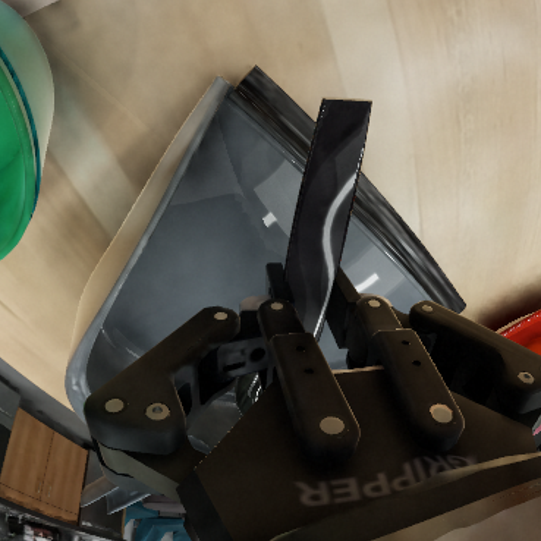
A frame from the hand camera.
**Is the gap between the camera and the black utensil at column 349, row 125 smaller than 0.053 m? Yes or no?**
No.

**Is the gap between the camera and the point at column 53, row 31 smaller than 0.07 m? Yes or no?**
No.

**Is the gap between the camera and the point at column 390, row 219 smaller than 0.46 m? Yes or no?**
Yes.

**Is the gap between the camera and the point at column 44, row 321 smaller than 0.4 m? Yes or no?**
Yes.

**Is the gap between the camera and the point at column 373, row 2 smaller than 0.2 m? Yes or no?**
Yes.

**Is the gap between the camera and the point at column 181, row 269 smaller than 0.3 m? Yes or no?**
Yes.

